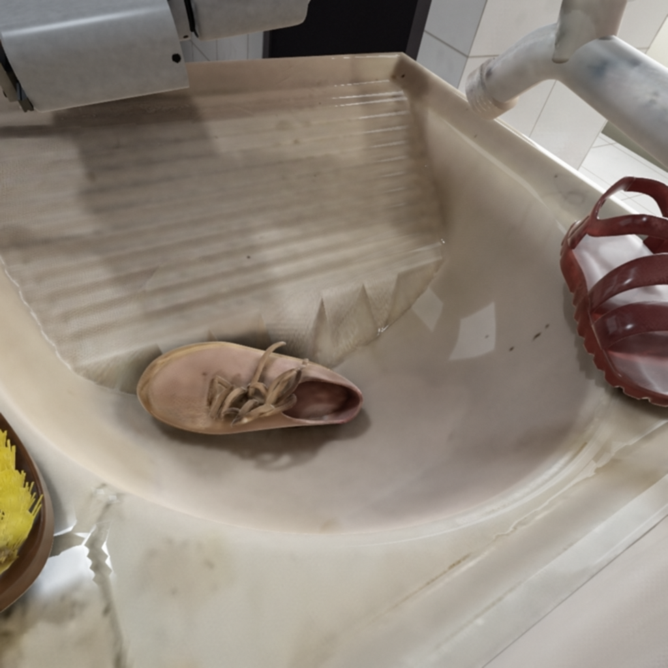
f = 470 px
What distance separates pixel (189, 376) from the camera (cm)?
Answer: approx. 34.8 centimeters
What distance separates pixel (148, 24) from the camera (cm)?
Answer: approx. 25.7 centimeters
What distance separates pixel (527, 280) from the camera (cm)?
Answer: approx. 41.4 centimeters
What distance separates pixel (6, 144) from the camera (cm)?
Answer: approx. 35.0 centimeters
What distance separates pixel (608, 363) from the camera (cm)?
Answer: approx. 26.5 centimeters
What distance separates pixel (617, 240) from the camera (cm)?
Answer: approx. 34.9 centimeters
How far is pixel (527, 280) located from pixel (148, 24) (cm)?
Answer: approx. 33.5 centimeters
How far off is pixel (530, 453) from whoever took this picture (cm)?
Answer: approx. 28.2 centimeters
